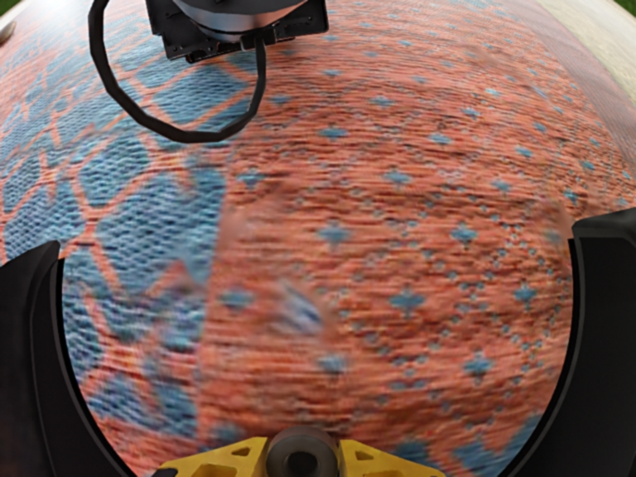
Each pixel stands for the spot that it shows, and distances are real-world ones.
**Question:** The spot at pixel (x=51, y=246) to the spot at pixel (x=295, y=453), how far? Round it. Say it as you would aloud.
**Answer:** ten centimetres

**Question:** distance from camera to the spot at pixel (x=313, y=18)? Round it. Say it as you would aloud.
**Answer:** fourteen centimetres

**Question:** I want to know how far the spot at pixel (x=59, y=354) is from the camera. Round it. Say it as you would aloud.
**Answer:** one centimetre

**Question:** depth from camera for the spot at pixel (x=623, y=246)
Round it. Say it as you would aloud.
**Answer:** one centimetre

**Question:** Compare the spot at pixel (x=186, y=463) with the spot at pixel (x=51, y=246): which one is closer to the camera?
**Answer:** the spot at pixel (x=51, y=246)

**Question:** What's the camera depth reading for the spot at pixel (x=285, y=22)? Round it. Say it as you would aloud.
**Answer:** fourteen centimetres

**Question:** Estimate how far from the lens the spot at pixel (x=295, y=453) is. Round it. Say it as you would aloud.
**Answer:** eight centimetres

